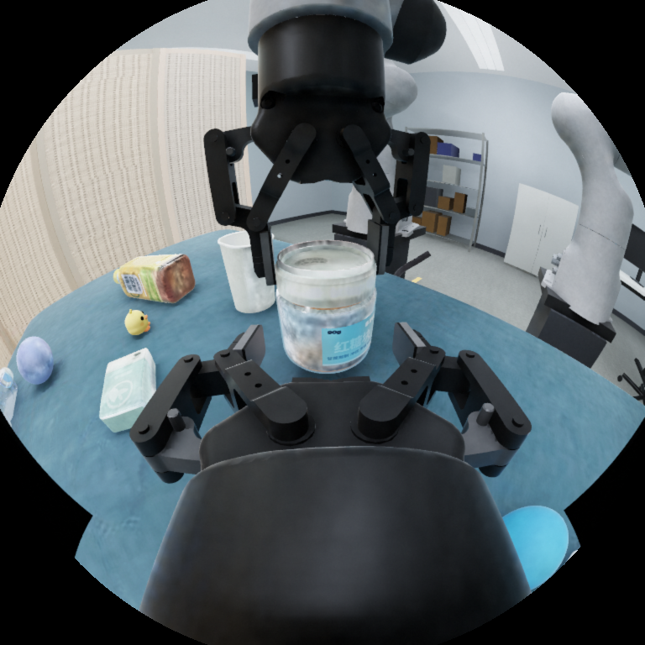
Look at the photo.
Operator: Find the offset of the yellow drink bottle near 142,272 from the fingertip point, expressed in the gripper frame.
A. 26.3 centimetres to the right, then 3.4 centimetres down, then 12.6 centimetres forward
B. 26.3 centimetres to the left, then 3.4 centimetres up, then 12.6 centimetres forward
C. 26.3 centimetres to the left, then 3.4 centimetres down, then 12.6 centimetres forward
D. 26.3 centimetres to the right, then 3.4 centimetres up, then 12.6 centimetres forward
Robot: B
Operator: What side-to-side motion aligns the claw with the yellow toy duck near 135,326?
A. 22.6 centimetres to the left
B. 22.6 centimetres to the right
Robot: A
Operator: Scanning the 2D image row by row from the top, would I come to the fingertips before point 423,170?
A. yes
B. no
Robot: B
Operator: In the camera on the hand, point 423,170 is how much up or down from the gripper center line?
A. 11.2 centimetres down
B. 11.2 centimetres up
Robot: B
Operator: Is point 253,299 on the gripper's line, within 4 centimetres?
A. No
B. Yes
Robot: A
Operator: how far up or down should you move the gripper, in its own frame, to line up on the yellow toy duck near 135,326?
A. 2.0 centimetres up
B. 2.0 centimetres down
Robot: B
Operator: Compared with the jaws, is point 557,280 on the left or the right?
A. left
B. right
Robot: B
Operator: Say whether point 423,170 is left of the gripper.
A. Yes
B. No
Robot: B
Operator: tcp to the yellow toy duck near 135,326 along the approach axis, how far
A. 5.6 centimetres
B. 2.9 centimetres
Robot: A
